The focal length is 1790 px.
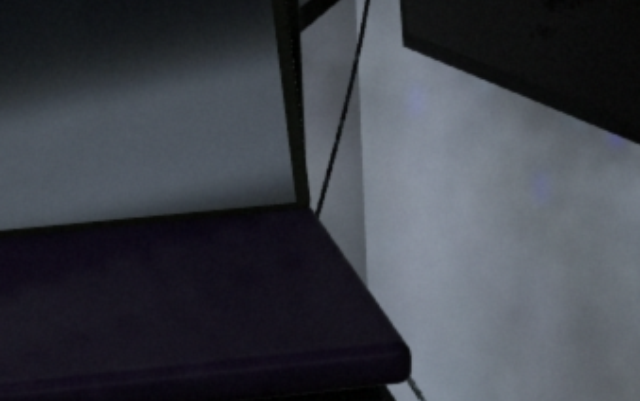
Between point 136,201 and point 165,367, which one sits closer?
point 165,367

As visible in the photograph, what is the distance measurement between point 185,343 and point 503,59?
863 millimetres

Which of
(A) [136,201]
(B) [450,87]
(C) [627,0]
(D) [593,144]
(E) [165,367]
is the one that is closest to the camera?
(E) [165,367]

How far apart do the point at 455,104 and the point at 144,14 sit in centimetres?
99.5

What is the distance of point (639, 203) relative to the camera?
73.83 inches

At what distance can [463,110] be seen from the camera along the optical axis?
7.237ft

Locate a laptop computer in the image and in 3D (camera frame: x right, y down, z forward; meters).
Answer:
(80, 182), at (-0.168, -0.013, 1.247)

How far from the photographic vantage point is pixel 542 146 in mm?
2041

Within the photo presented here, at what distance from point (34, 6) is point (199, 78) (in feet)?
0.415

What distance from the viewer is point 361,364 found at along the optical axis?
3.344 feet

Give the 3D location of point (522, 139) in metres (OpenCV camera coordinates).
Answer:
(0.234, -0.071, 2.082)

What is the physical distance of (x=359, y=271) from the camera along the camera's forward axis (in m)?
2.560

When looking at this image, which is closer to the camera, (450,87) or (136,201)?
(136,201)

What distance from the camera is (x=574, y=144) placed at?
1975 mm

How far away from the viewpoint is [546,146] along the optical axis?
6.669 feet

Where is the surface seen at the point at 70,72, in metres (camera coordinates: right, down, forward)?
(-0.176, -0.090, 1.256)

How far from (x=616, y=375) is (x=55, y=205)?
91.3 centimetres

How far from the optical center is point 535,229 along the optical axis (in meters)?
2.089
